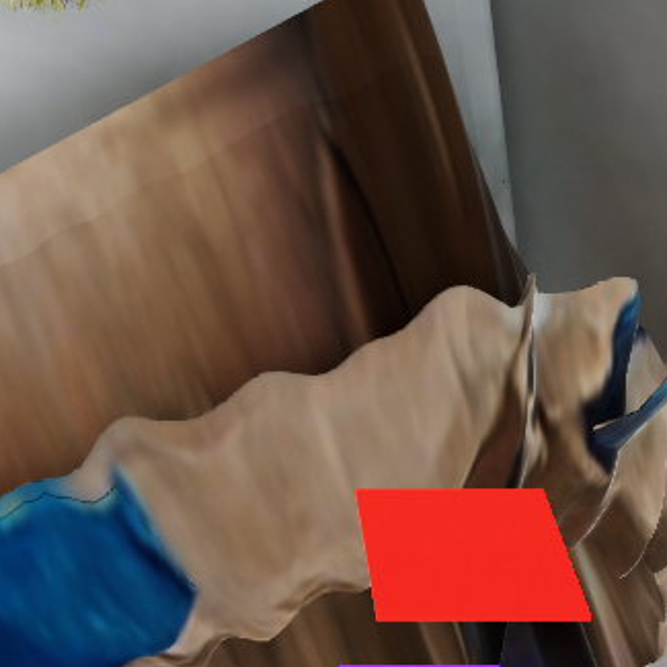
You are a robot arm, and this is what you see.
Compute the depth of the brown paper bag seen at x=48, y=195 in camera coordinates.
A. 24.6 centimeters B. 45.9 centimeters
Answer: A.
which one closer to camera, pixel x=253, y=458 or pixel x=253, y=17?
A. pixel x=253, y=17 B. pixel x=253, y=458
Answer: B.
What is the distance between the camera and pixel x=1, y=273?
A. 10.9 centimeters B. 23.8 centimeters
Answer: B.
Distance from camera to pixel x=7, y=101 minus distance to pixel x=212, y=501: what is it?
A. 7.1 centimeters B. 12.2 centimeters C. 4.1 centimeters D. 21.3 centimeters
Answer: C.
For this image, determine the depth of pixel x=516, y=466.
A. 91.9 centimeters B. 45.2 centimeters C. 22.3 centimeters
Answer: C.
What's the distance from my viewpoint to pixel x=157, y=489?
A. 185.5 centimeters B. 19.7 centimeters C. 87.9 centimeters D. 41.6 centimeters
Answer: B.
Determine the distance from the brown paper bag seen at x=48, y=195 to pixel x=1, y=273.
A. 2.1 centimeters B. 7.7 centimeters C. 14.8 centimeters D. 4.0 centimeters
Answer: A.
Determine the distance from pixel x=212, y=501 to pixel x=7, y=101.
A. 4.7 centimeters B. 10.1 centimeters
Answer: B.
